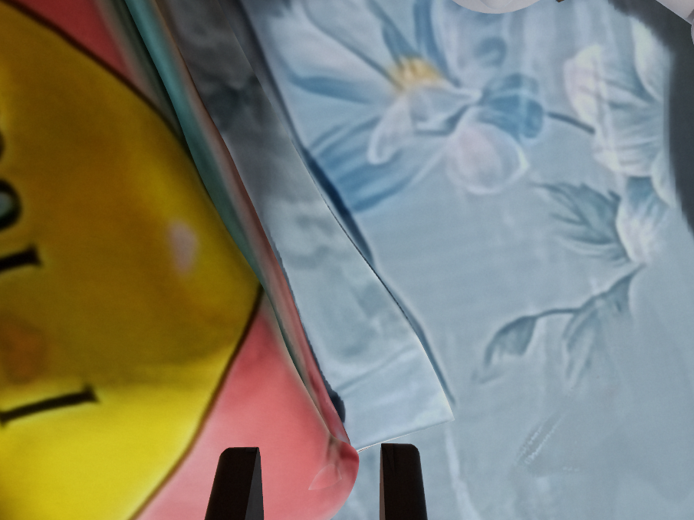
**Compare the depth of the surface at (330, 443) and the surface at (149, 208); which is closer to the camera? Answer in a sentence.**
The nearer to the camera, of the surface at (330, 443) and the surface at (149, 208), is the surface at (149, 208).

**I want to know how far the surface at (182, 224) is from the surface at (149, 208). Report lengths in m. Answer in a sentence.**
The segment joining the surface at (182, 224) and the surface at (149, 208) has a length of 0.019 metres.

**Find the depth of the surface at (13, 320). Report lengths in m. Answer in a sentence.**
The distance between the lens and the surface at (13, 320) is 0.381 metres.

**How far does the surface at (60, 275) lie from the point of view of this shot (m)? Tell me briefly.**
The surface at (60, 275) is at a depth of 0.373 metres.

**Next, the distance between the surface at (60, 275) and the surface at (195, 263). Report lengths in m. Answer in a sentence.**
The distance separating the surface at (60, 275) and the surface at (195, 263) is roughly 0.060 metres.

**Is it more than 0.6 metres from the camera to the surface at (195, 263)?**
Nope.

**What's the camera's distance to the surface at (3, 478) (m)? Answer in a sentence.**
Along the camera's viewing axis, the surface at (3, 478) is 0.403 metres out.

